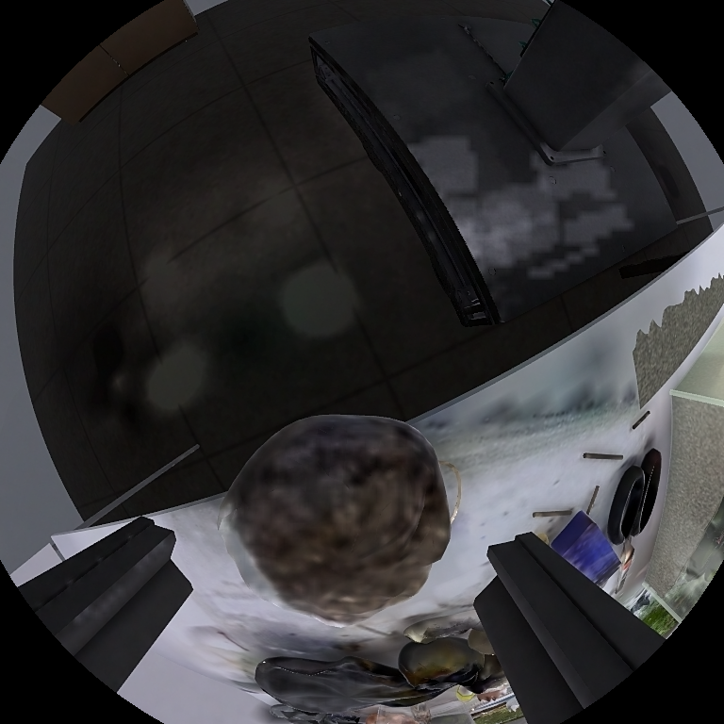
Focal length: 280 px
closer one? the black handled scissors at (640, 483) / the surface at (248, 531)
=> The surface at (248, 531)
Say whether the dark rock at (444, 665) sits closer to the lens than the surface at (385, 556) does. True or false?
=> False
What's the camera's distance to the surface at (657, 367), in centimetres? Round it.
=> Approximately 10 cm
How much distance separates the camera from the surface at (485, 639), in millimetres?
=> Approximately 94 mm
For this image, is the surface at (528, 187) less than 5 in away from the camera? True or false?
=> False
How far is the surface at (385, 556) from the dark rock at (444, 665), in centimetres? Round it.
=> Approximately 14 cm
